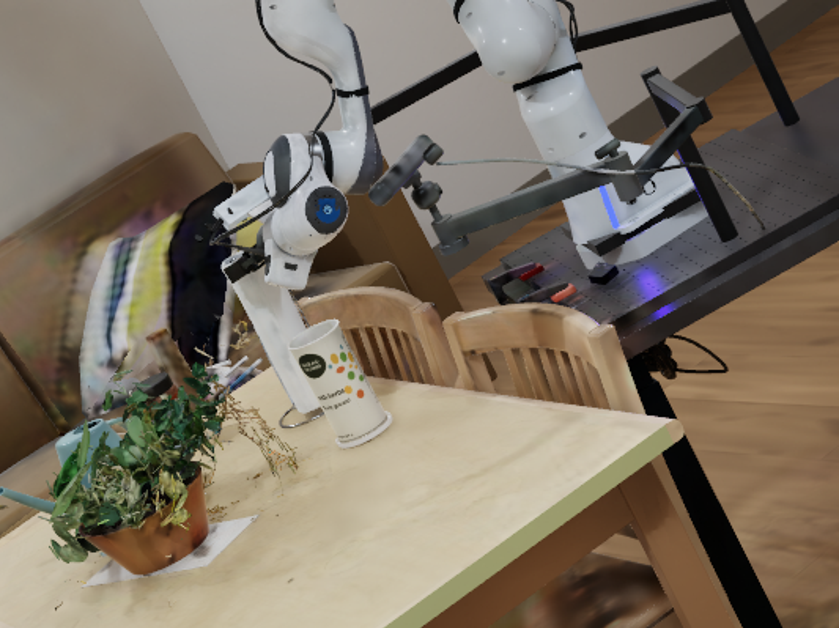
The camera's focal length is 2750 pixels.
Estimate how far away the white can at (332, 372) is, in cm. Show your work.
Physical size ≈ 19.0 cm
Edges: (309, 327), (365, 435)
Apparent size = √((365 − 309)² + (435 − 327)²) = 122 px
Depth = focal length × physical size / apparent size = 2750 × 19.0 / 122 = 428.3 cm
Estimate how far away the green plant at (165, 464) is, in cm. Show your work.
Physical size ≈ 36.5 cm
Edges: (52, 552), (242, 406)
Apparent size = √((242 − 52)² + (552 − 406)²) = 240 px
Depth = focal length × physical size / apparent size = 2750 × 36.5 / 240 = 418.2 cm
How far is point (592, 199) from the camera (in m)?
4.219
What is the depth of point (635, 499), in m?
3.694
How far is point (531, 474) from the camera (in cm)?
374.6
